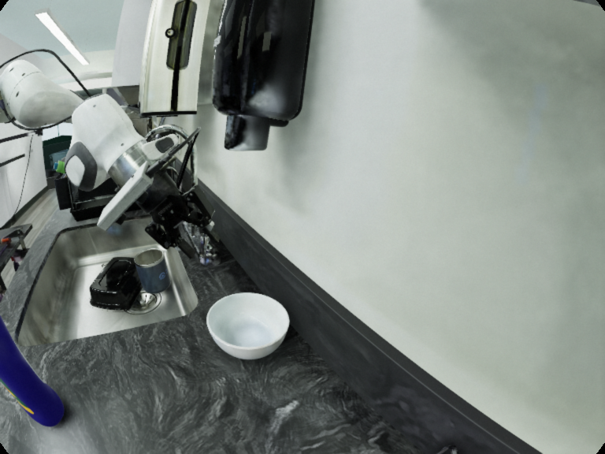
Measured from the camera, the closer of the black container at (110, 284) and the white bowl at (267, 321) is the white bowl.
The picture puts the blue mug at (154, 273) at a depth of 59.6 cm.
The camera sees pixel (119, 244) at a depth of 73.8 cm.
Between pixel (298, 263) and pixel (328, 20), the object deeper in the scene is pixel (298, 263).
